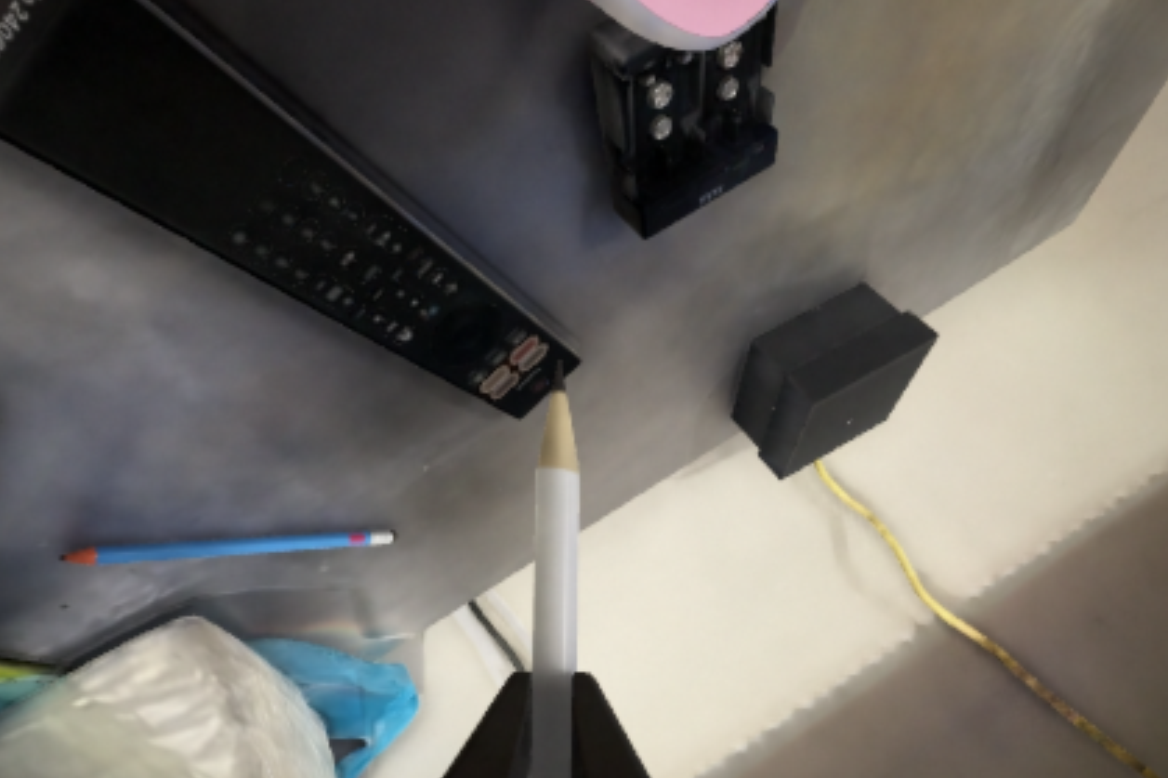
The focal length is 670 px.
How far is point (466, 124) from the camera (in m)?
0.224
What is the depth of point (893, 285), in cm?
49.0
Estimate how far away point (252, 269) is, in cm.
20.4
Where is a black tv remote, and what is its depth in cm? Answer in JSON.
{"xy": [124, 104], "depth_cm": 15.7}
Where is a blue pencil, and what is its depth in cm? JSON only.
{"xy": [294, 542], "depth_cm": 33.5}
